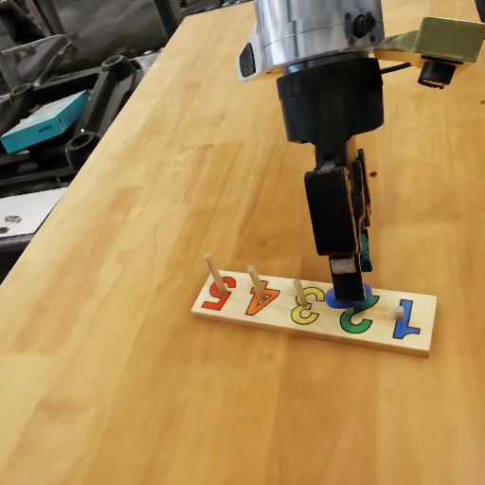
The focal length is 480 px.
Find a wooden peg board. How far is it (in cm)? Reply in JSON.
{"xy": [408, 313], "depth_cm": 39.2}
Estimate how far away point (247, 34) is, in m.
0.955
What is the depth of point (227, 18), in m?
1.055
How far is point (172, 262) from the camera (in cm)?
53.5
